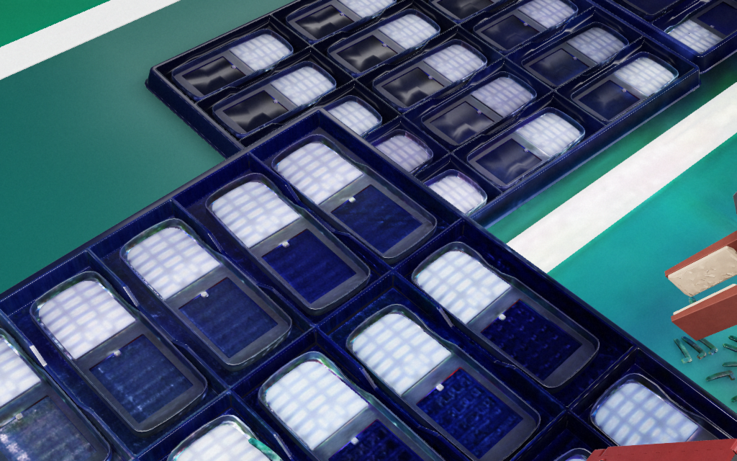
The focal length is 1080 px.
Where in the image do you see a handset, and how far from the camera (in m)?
(175,274), 0.678 m

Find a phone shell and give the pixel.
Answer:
(306, 83)

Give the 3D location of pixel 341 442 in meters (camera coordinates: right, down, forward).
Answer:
(-0.015, 0.119, 0.607)

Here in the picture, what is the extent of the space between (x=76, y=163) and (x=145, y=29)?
0.661 ft

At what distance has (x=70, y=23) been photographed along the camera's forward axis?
3.600ft

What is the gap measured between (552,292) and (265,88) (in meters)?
0.46

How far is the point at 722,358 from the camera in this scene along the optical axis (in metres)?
0.85

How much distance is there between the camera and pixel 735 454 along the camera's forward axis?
38.9 centimetres

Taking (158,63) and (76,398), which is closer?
(76,398)

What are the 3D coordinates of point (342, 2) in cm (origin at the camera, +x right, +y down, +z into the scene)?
(-2.7, -24.0, 113.7)

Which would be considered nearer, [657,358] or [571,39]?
[657,358]

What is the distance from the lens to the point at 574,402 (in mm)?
616

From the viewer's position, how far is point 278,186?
73.1 centimetres

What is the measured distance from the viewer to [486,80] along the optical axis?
3.468ft

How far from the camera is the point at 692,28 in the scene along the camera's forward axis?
3.738 feet

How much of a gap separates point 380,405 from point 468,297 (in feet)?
0.33

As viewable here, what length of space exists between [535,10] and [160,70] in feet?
1.31

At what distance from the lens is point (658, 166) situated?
1001 millimetres

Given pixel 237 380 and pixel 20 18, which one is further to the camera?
pixel 20 18
